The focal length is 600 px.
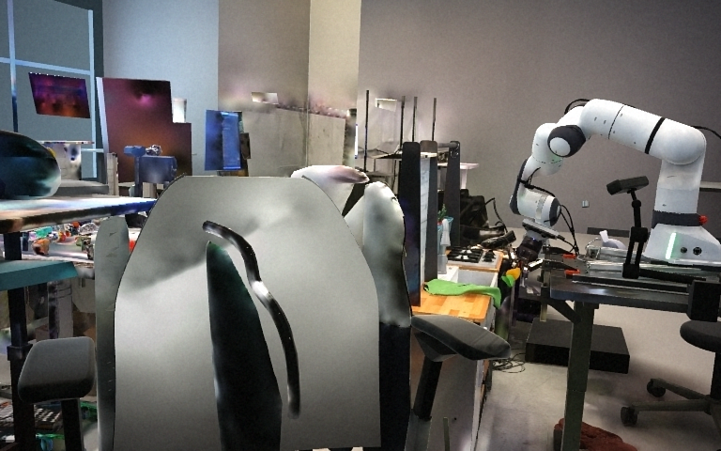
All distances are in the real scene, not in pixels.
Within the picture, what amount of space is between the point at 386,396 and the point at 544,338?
2015mm

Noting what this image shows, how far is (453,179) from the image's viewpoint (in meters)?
2.804

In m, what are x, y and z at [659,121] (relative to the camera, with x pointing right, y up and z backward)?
(0.853, 0.296, -1.719)

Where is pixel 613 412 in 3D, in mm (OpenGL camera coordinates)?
(1045, -774, -2487)

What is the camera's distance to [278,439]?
2.747 ft

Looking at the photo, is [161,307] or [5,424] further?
[5,424]

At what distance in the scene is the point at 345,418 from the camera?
1.206 m

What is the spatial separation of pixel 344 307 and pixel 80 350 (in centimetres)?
50.8

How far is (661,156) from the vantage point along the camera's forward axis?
1707 millimetres

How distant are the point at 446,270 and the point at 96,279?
1.463 meters

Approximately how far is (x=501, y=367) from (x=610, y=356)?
0.532 metres

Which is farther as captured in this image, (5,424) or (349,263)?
(5,424)

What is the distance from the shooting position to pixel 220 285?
865 mm

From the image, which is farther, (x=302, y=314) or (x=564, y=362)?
(x=564, y=362)

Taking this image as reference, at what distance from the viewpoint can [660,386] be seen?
8.643ft

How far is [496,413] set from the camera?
7.993 feet

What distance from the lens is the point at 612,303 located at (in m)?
1.561
